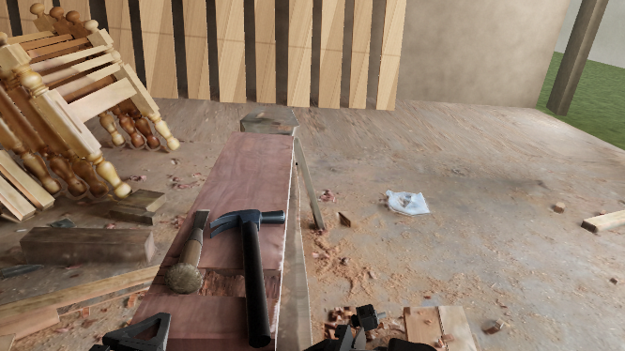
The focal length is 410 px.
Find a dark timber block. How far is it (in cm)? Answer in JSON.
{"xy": [80, 247], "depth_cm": 126.9}
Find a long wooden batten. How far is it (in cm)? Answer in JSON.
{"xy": [18, 310], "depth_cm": 103.8}
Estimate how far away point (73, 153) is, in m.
1.521
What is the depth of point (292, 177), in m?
1.049
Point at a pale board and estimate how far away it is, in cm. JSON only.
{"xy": [459, 326], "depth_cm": 110.0}
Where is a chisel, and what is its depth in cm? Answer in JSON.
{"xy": [179, 282], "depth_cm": 55.0}
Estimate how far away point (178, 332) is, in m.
0.502
